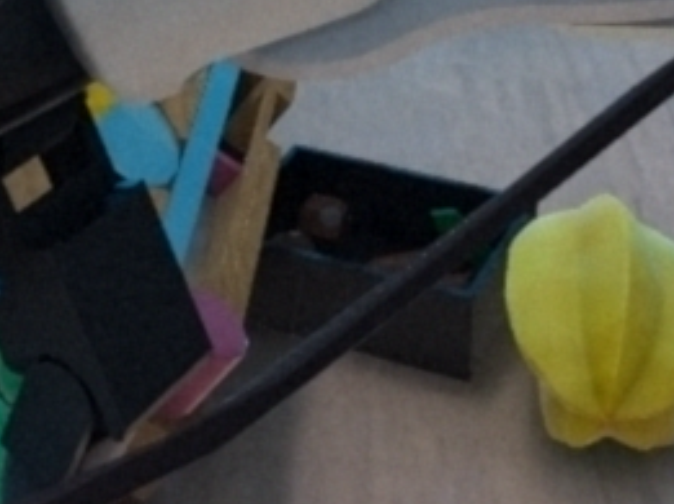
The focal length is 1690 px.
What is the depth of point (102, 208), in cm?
27.9
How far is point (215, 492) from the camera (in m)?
0.477
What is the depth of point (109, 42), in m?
0.243
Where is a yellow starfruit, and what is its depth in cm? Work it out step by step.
Pixel: (569, 301)
Edge pixels: (581, 208), (664, 444)
Apparent size = √((664 − 581)² + (444 − 208)²) = 250 px
Actual size ≈ 7.6 cm
Depth = focal length × actual size / apparent size = 1690 × 7.6 / 250 = 51.4 cm
